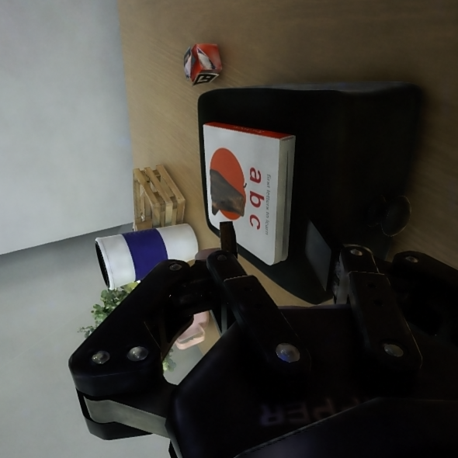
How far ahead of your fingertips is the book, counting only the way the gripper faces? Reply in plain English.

0.06 meters forward.

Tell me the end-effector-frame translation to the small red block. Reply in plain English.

It's 0.04 meters to the left, 0.10 meters up and 0.24 meters forward.

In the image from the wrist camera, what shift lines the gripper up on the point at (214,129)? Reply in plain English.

Just 0.03 meters to the left and 0.04 meters up.

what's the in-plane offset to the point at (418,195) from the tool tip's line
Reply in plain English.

Approximately 0.10 meters to the right and 0.01 meters up.

